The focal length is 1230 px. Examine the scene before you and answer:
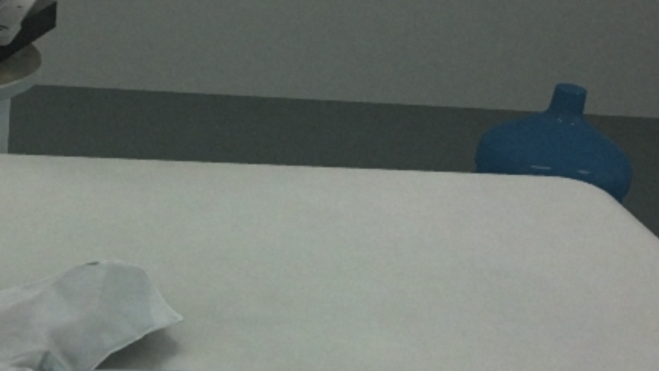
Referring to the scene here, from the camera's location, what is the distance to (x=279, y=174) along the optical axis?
91.5 cm

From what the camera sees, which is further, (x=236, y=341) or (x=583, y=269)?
(x=583, y=269)

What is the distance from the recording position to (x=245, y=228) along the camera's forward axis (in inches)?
32.16

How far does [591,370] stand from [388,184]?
10.34 inches

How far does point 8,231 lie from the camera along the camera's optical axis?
759 mm

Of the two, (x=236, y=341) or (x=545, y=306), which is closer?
(x=236, y=341)

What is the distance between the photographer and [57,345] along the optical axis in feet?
2.028

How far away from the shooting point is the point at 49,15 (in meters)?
1.193

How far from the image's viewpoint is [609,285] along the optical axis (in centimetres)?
82.3

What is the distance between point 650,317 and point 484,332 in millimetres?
122

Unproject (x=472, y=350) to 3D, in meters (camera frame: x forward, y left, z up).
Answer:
(0.711, -0.082, -0.095)

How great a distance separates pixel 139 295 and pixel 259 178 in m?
0.277

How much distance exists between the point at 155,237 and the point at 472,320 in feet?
0.676

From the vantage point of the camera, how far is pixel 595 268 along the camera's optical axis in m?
0.844

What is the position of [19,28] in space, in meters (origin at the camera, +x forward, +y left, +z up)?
(1.116, 0.284, 0.144)

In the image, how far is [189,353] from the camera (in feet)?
2.162
